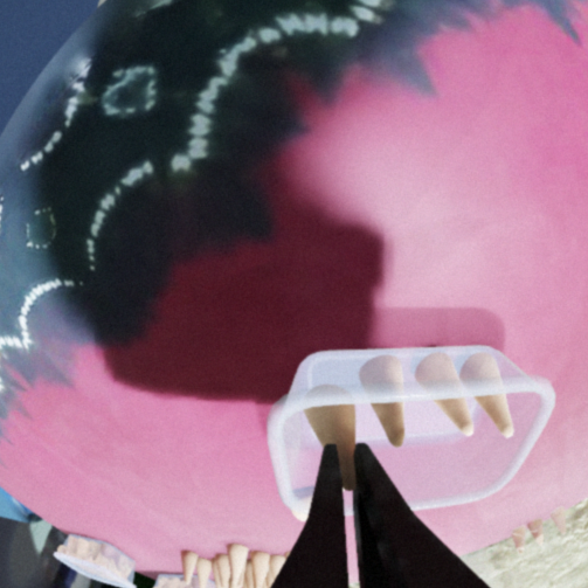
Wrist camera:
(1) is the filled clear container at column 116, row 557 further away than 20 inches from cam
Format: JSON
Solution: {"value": false}
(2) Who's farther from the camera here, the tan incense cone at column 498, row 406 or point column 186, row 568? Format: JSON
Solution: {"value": "point column 186, row 568"}
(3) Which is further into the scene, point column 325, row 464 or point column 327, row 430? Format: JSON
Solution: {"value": "point column 327, row 430"}
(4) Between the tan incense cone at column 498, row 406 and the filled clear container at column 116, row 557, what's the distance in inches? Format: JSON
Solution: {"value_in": 16.7}
